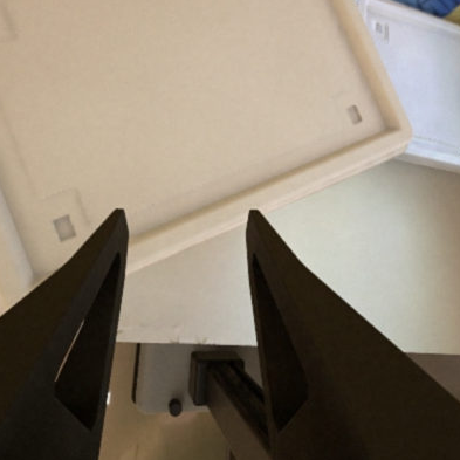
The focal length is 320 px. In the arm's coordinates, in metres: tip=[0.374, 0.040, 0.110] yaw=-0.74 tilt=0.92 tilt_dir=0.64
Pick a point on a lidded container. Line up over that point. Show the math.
Lidded container: at (83, 50)
Going straight down, the gripper lands at: (141, 228)
Error right in the picture ~ -0.058 m
Error up in the picture ~ 0.168 m
Picture right, in the arm's axes = (cos(yaw), sin(yaw)) = (cos(-0.74), sin(-0.74)) = (0.738, -0.674)
Picture up, in the arm's axes = (-sin(yaw), cos(yaw)) = (0.674, 0.738)
Move = error right * picture right + error up * picture up = -0.058 * (0.738, -0.674) + 0.168 * (0.674, 0.738) = (0.070, 0.163) m
Target = tip + move = (0.374, 0.040) + (0.070, 0.163) = (0.444, 0.203) m
Distance to move = sqrt(0.070**2 + 0.163**2) = 0.177 m
Already lined up (within 0.02 m)? 0.177 >= 0.02, so no
